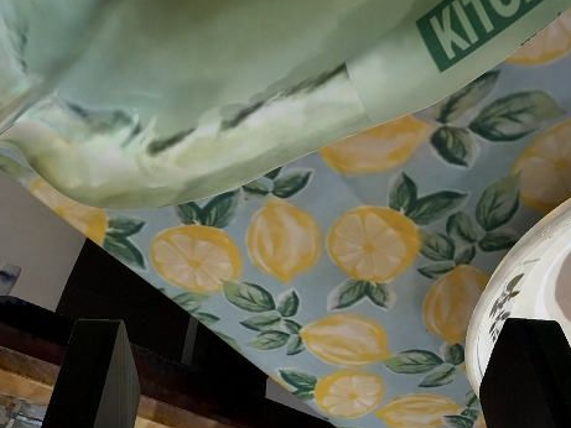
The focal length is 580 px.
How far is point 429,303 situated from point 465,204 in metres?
0.109

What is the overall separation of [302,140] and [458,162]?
0.271 meters

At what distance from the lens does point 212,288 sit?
0.517m

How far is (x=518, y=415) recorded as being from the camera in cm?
8.8

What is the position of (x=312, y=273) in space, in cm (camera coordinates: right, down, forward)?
(2.3, 5.2, 50.5)

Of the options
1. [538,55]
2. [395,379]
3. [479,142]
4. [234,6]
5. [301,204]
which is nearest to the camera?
[234,6]

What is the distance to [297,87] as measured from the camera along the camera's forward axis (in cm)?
18.4

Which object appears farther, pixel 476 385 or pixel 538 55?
pixel 476 385

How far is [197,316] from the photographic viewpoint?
53.8 centimetres

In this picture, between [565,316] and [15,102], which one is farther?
[565,316]

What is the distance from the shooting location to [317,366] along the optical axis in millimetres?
578

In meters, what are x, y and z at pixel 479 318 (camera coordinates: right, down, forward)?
(0.143, 0.077, 0.430)

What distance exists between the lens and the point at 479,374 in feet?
1.558

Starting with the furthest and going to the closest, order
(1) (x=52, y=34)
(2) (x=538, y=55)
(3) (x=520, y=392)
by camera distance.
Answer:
(2) (x=538, y=55)
(1) (x=52, y=34)
(3) (x=520, y=392)

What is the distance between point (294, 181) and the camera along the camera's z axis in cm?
45.0

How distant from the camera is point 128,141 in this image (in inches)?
7.66

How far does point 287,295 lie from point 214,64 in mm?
330

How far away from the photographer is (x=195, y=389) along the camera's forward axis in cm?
71.2

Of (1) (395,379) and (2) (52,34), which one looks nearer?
(2) (52,34)

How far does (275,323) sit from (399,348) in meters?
0.123

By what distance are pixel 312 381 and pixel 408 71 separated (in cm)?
46.7

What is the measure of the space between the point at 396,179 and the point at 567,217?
0.122m

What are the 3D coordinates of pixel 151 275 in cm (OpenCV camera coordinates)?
(-11.8, 5.4, 50.8)
